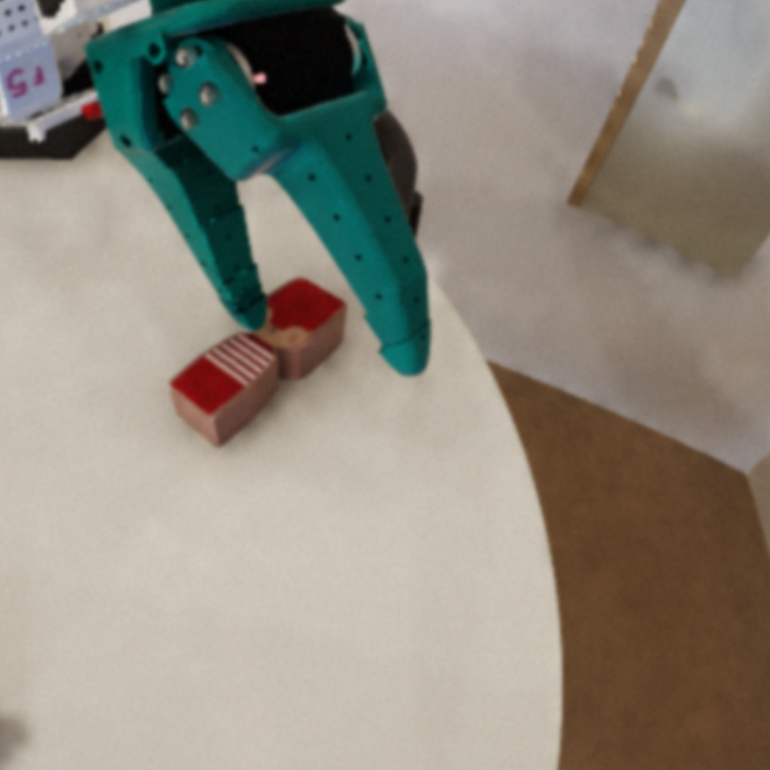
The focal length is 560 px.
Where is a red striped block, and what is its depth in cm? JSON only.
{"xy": [239, 397], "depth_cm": 18.5}
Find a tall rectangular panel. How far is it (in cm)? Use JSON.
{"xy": [683, 138], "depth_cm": 60.2}
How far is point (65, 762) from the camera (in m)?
0.138
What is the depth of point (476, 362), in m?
0.224
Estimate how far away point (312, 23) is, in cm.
9.3
